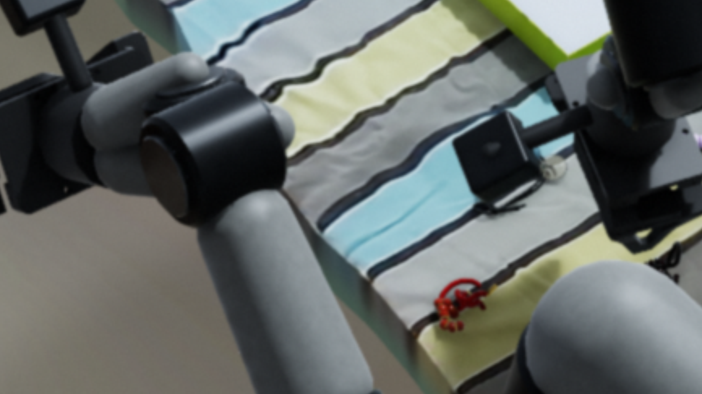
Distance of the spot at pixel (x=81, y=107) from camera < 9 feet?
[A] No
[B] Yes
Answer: B
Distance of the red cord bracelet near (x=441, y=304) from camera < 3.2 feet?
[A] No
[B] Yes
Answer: A
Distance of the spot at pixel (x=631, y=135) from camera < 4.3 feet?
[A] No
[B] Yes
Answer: A
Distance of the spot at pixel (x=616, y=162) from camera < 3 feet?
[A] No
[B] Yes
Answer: A
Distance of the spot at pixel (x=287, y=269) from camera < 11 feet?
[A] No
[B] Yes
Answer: B
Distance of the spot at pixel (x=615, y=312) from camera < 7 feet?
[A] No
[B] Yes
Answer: B
